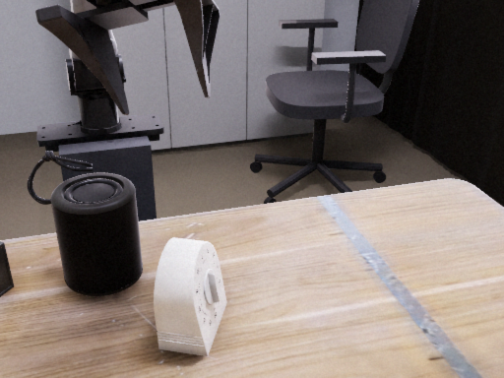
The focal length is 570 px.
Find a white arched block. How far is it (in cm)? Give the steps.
Pixel: (185, 331)
Edges: (183, 353), (197, 240)
Size in pixels = sqrt((197 - 183)^2 + (353 - 240)^2) = 114 px
True size ≈ 10.0 cm
Depth = focal length * true size / size in pixels = 570 * 10.0 / 114 = 50.0 cm
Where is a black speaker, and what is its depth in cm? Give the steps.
Pixel: (99, 205)
Edges: (56, 232), (135, 200)
Size in pixels = sqrt((135 - 56)^2 + (232 - 200)^2) = 85 px
True size ≈ 8.1 cm
Depth = focal length * true size / size in pixels = 570 * 8.1 / 85 = 54.3 cm
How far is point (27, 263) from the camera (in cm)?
61.7
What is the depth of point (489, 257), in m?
0.637
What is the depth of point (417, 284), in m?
0.591
